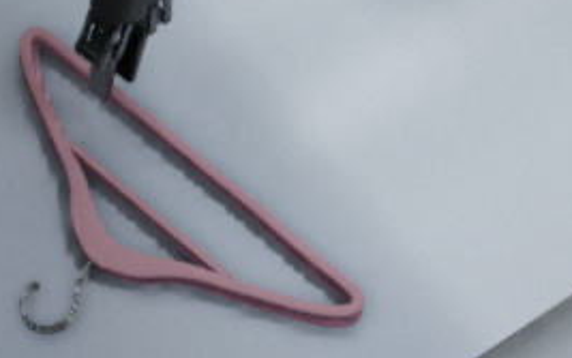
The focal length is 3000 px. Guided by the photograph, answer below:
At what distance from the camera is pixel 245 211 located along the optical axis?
2.657m

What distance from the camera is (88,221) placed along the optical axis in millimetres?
2640

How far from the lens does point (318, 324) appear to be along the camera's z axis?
8.574ft

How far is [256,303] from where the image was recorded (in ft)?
8.591

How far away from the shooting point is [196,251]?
8.617 ft

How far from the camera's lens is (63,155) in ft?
8.755

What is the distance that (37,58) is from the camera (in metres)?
2.728

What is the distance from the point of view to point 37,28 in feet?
8.940

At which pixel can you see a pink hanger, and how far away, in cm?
(123, 262), 262.2 cm
